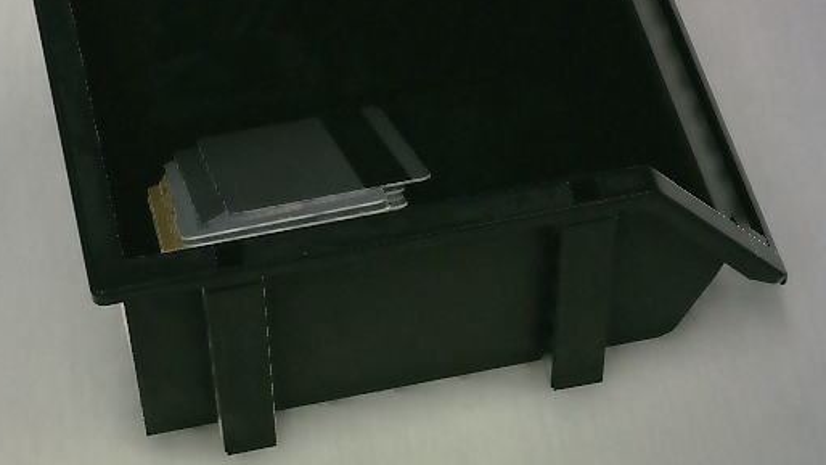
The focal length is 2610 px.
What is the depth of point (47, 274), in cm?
73.4
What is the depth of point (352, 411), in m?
0.700
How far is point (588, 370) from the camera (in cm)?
69.6
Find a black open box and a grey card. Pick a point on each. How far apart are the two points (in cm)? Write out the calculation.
Black open box: pixel (537, 192), depth ≈ 64.2 cm
Grey card: pixel (262, 174), depth ≈ 70.8 cm
Offset in the image plane ≈ 6.9 cm
Depth offset = 70.8 - 64.2 = 6.6 cm
Total distance = √(offset in the image plane² + depth offset²) = √(6.9² + 6.6²) = 9.5 cm
